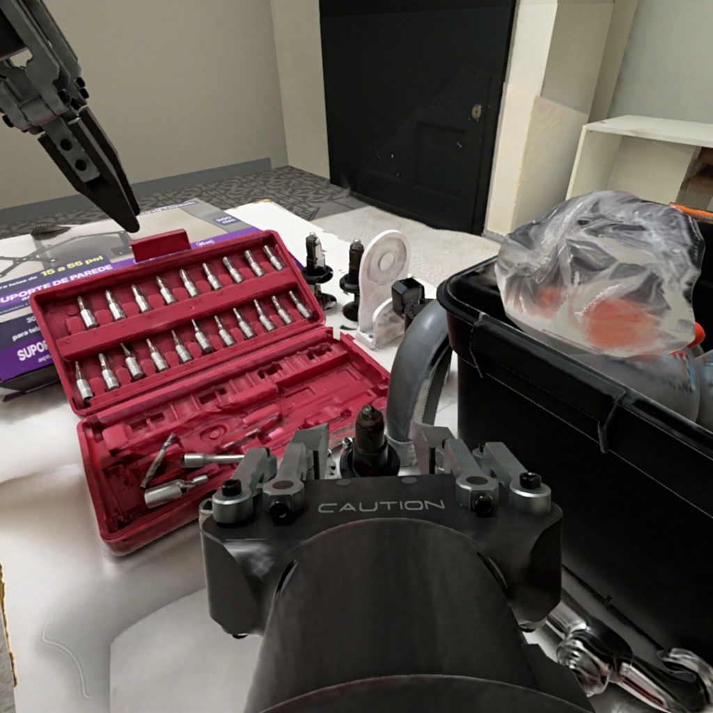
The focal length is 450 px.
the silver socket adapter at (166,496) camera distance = 294 millimetres
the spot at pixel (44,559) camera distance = 284 millimetres
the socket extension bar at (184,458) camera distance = 317 millimetres
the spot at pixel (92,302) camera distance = 414 millimetres
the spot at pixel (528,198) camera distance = 1826 millimetres
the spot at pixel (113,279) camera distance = 421 millimetres
